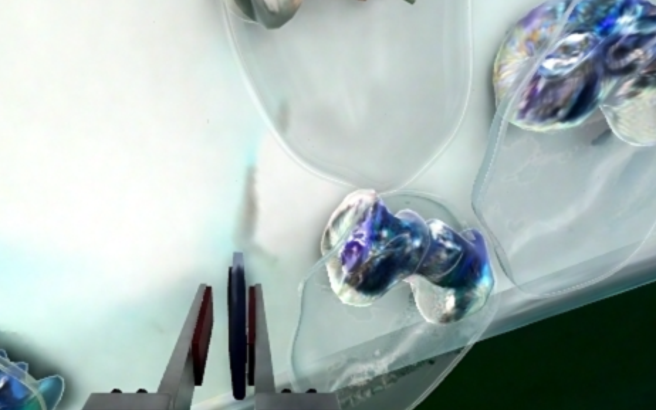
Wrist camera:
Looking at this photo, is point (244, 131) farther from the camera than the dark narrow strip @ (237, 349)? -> Nope
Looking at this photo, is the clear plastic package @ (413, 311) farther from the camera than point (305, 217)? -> Yep
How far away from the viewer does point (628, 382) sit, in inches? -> Roughly 12.5in
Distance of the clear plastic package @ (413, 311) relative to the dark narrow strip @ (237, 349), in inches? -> Roughly 4.9in
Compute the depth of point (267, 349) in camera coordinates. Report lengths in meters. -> Roughly 0.121m
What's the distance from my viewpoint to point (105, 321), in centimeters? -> Roughly 19.1cm
